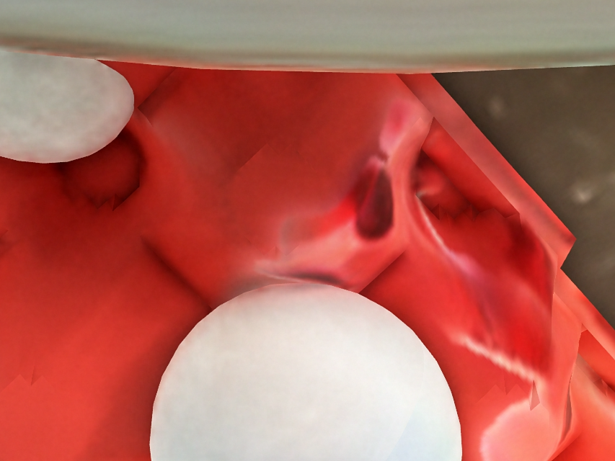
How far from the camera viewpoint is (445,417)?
0.11 metres

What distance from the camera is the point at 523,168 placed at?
0.16 meters

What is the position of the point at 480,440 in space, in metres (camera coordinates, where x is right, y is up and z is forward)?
(0.025, -0.030, 0.115)

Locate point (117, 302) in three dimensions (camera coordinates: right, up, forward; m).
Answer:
(-0.029, -0.011, 0.125)

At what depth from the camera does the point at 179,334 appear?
13.1 centimetres

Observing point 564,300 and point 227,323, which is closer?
point 227,323

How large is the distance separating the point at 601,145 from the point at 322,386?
88mm

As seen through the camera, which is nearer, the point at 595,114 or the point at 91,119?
the point at 91,119

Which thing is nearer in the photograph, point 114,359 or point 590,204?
point 114,359

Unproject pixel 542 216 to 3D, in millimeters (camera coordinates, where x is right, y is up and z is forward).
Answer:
(42, 2, 143)

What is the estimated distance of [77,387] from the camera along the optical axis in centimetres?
11.2

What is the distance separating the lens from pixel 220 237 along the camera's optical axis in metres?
0.11

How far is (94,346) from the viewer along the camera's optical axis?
0.12 meters

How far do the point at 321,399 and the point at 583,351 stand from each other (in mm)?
79

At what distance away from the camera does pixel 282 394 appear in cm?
9.8

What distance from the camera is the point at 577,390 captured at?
153 millimetres

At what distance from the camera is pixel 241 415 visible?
9.8 centimetres

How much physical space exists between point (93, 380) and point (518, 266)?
70mm

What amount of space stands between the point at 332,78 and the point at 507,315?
45 millimetres

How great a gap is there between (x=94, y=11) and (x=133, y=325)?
0.325 feet

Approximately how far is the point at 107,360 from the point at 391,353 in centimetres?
4.2
